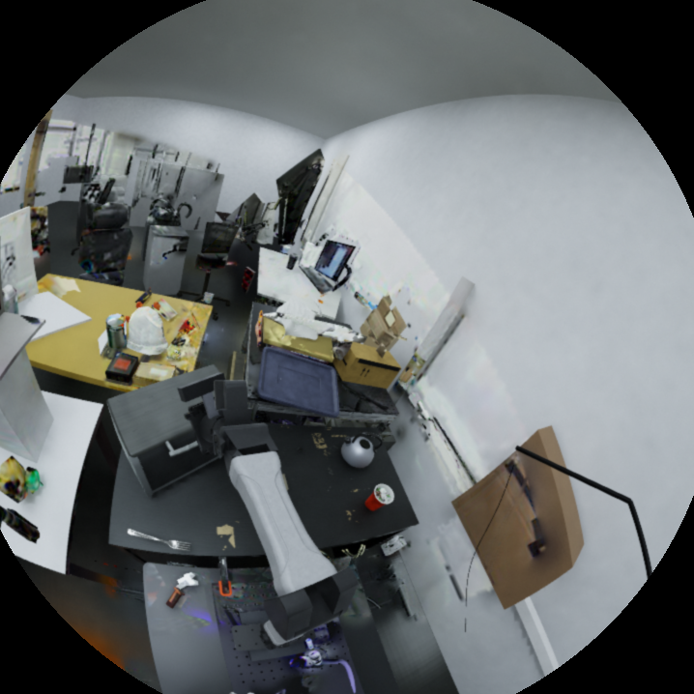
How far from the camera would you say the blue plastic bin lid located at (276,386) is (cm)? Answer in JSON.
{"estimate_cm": 96.1}
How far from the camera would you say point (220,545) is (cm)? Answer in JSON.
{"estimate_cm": 50.8}
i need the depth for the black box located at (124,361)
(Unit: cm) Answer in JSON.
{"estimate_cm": 75.0}
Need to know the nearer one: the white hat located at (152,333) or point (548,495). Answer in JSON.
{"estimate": "point (548,495)"}
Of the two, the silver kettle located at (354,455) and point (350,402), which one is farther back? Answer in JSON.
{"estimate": "point (350,402)"}
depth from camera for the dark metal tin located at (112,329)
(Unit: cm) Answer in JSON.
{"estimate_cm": 74.5}
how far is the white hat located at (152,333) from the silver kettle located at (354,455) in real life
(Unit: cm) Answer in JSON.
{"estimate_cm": 94.9}
